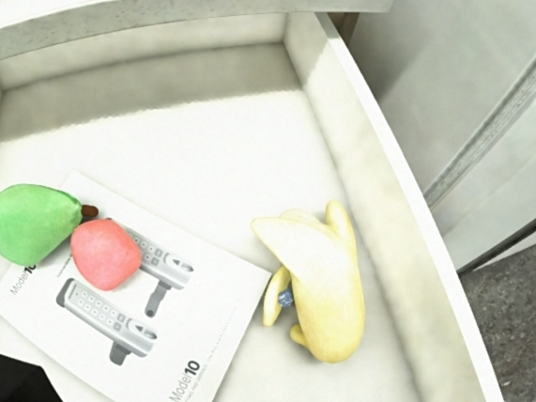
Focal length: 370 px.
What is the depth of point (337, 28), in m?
0.36
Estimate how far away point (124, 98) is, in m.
0.35
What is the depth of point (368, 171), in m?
0.30
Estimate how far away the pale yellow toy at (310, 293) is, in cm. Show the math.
True size ≈ 11.7 cm
Edges: (298, 209), (320, 360)
Size in pixels = sqrt((320 - 298)^2 + (360 - 209)^2) = 153 px
Distance from the camera = focal length * true size / size in pixels = 370 * 11.7 / 153 = 28.3 cm
